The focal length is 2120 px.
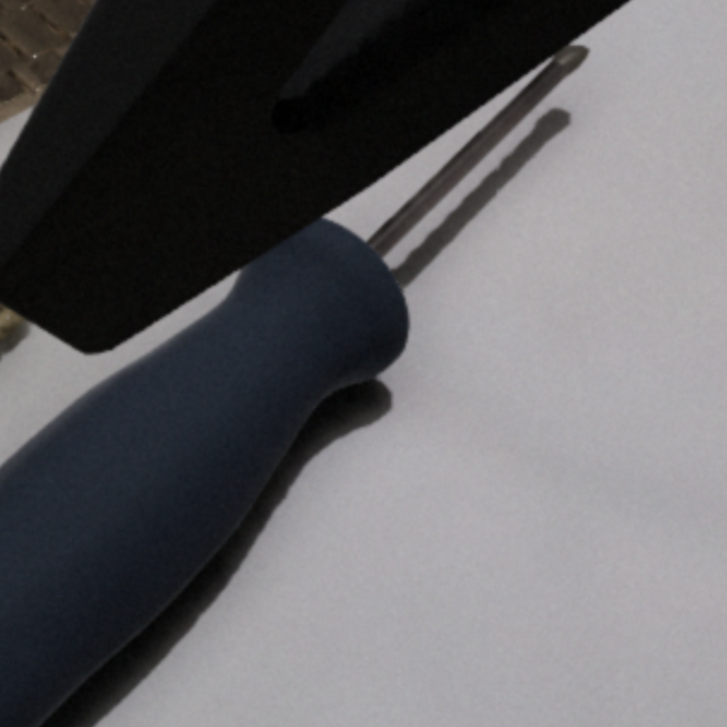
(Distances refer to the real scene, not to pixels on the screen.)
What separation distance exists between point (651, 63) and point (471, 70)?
0.781 feet

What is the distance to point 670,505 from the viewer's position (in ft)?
0.92

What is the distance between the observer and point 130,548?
0.24 m

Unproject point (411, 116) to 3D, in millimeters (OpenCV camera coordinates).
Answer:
(2, -13, 110)

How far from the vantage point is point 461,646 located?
0.26 metres

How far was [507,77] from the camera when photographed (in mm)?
115

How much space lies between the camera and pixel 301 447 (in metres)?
0.28

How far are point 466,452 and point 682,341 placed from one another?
0.04 metres

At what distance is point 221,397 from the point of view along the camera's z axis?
25.9 centimetres

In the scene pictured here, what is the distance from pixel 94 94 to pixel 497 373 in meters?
0.21

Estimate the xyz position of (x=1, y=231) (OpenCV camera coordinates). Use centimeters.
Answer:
(-1.6, -0.6, 9.4)

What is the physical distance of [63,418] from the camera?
0.26 m

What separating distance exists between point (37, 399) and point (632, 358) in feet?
0.27

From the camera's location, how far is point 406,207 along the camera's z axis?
29.7 centimetres
